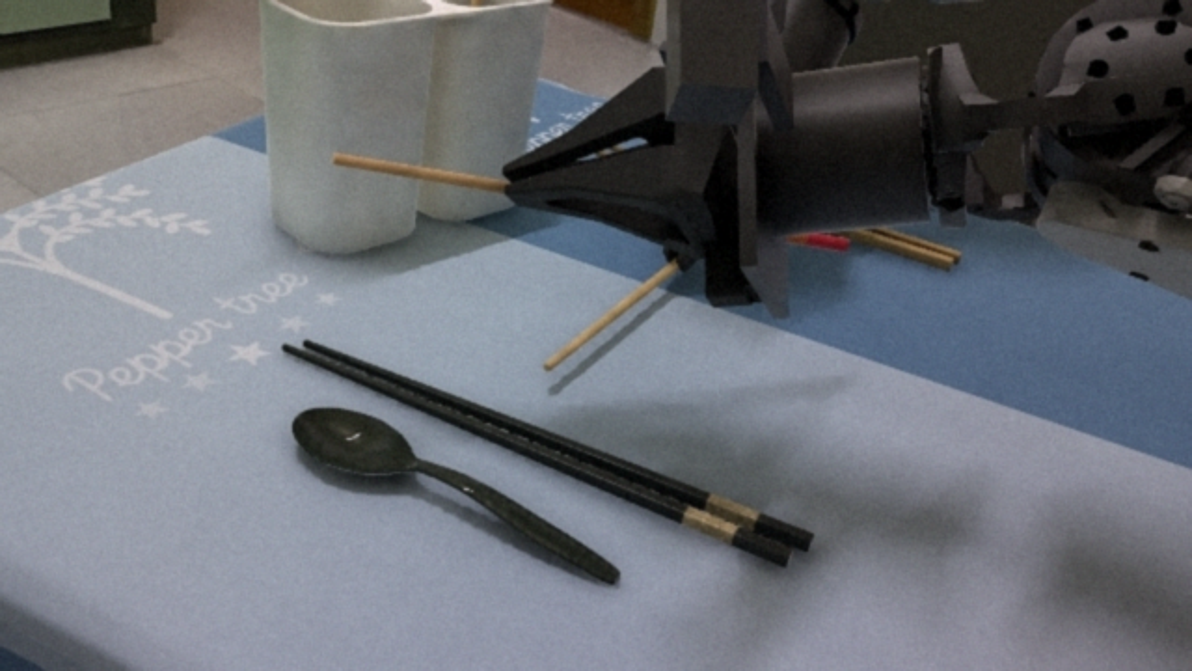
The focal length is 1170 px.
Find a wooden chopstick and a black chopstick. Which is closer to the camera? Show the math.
Wooden chopstick: at (600, 327), depth ~ 54.2 cm
Black chopstick: at (617, 489), depth ~ 45.5 cm
Compare the depths: 45.5 < 54.2
Closer to the camera: black chopstick
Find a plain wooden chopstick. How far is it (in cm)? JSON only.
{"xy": [872, 237], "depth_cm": 69.2}
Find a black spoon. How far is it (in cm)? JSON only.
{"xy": [362, 433], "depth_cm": 46.2}
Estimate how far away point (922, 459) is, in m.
0.511
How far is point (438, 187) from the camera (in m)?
0.632
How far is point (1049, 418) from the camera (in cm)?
55.6
